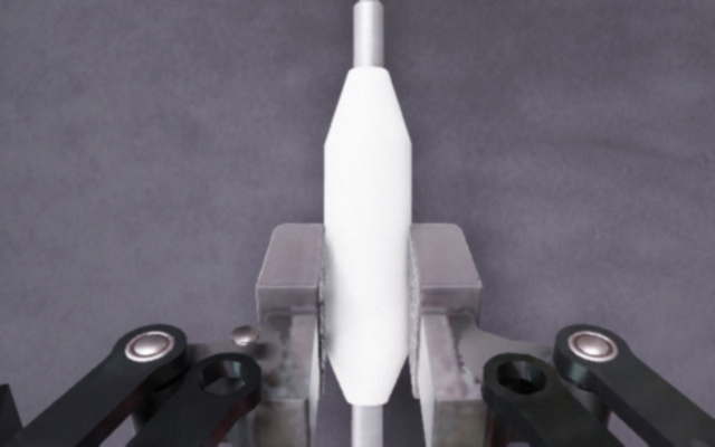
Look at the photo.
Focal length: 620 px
From pixel (269, 96) to the spindle located at (360, 119) it is 1.8 in.
Seen from the camera, the spindle located at (360, 119) lies at a depth of 3.5 in.
The distance between the lens and pixel (474, 440) is 2.6 in.
